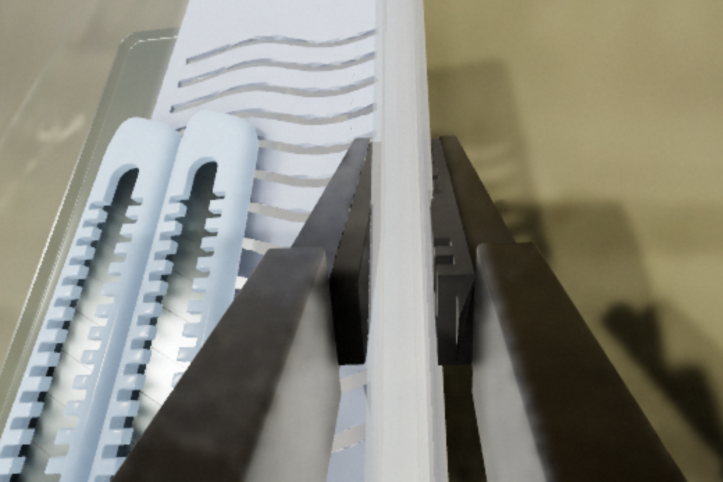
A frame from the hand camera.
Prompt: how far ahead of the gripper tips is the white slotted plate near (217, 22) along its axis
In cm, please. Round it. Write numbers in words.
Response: nine centimetres

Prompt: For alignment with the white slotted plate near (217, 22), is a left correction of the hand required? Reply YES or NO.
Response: YES

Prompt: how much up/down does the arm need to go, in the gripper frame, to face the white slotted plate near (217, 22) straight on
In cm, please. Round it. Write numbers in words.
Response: up three centimetres

